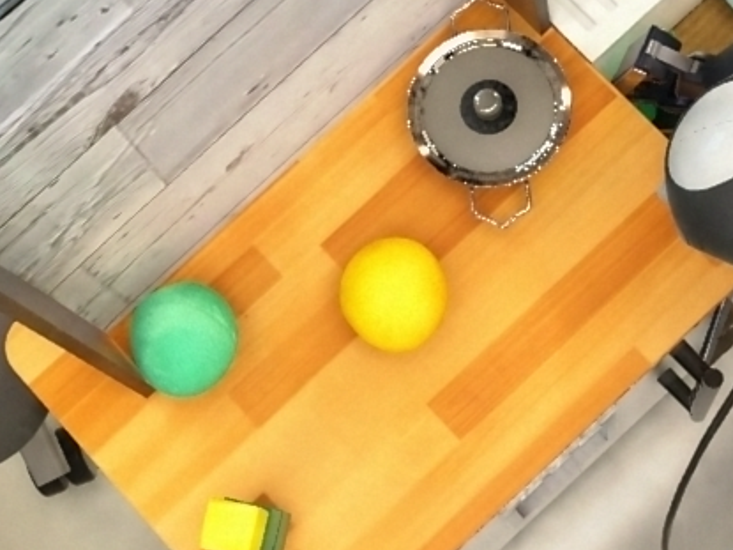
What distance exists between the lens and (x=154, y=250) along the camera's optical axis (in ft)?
3.441

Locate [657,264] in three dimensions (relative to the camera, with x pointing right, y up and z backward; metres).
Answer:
(0.179, 0.006, -1.061)

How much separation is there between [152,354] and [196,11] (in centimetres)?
26.0

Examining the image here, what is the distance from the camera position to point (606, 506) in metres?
1.601

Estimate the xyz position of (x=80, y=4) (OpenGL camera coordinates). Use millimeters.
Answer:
(-124, 117, -752)

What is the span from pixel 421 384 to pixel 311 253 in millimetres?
109

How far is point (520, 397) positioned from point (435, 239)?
0.112 metres

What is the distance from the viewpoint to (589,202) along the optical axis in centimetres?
107.5

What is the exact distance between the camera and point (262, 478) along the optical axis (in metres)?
1.066

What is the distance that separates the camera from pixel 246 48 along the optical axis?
922mm

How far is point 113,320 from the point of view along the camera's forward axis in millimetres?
1091

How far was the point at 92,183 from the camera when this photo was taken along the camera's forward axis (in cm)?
91.3

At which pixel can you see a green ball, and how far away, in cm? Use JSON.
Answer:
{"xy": [182, 352], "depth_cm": 102.8}

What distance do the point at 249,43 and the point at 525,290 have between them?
255 mm

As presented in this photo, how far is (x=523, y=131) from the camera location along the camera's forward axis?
105.7 centimetres
